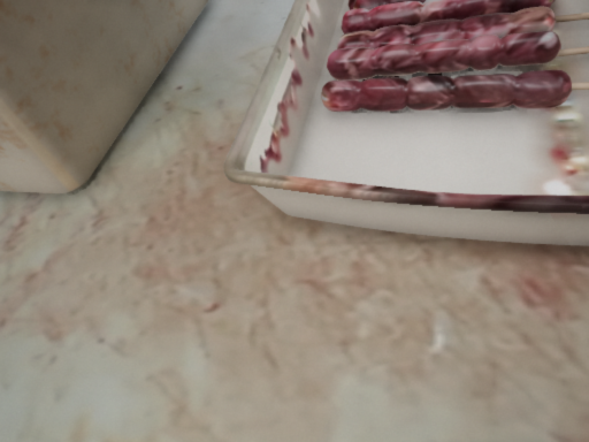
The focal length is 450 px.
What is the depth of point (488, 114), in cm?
27.8
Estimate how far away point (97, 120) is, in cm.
33.6
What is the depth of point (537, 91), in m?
0.257
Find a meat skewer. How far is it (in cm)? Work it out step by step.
Position in the image: (518, 44)
Endpoints: (326, 68), (561, 44)
Apparent span = √((561 − 326)² + (68 − 44)²) = 236 px
Actual span ≈ 14.7 cm
Depth = focal length × actual span ÷ apparent span = 450 × 14.7 ÷ 236 = 28.0 cm
